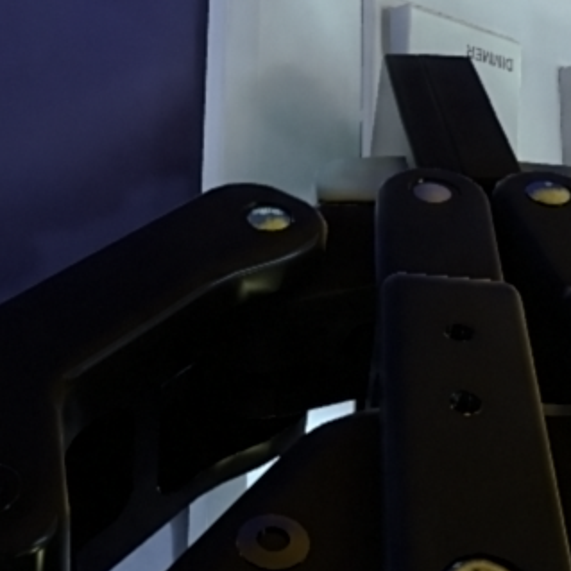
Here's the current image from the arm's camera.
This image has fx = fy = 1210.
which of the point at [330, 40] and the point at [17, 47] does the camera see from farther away The point at [330, 40].
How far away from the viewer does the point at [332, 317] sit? 12.1 cm.
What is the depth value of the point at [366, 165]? 14.0 cm.
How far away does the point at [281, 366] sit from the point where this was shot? 12.3 cm.
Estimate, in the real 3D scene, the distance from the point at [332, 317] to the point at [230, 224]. 1.4 cm.
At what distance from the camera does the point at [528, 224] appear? 12.0 cm.
